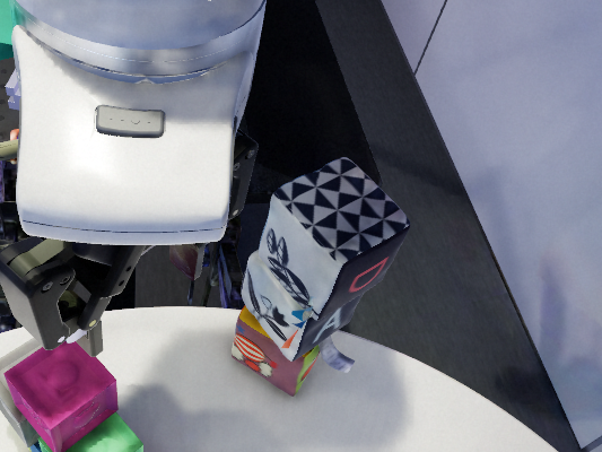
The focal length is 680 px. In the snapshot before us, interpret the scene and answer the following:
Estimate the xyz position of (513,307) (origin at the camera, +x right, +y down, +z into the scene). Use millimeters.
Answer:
(533, 206, 1728)

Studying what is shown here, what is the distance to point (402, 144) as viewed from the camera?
6.605 ft

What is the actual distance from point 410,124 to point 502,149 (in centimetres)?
38.9

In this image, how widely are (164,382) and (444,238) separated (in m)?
1.284

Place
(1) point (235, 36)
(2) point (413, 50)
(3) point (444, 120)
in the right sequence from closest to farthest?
1. (1) point (235, 36)
2. (3) point (444, 120)
3. (2) point (413, 50)

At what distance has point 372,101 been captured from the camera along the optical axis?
2103mm

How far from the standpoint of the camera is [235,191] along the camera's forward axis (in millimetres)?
376

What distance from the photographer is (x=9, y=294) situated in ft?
0.992

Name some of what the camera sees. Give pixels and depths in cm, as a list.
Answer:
- magenta block (69, 403): 46.1 cm

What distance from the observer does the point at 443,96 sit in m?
2.023

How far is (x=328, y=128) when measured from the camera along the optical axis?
0.836 meters

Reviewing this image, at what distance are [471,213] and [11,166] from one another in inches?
56.16

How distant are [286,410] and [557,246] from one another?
1.082 m

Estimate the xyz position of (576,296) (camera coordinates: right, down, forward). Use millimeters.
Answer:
(599, 153, 1499)

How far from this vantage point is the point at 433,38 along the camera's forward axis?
2.066 m

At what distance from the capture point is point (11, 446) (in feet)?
1.923

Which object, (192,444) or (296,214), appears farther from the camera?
(192,444)

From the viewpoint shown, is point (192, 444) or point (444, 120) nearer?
point (192, 444)
